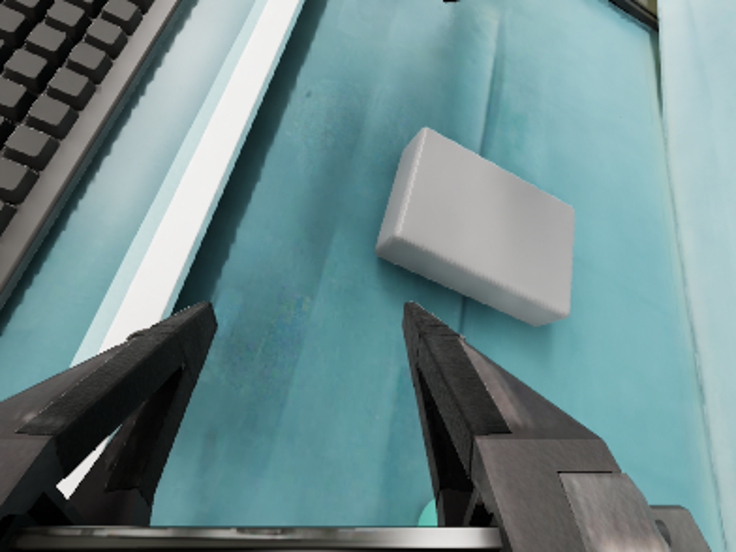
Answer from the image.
Please estimate the real-world length of the grey box at [453, 237], taking its longest visible dimension. Report lengths in mm. 132
please estimate depth for the white board at [190, 224]
Report lengths in mm. 200
Grasp planning: width of the grey box at [453, 237] (mm)? 91
what is distance of the grey box at [453, 237] to the camera
Report lengths in mm. 269
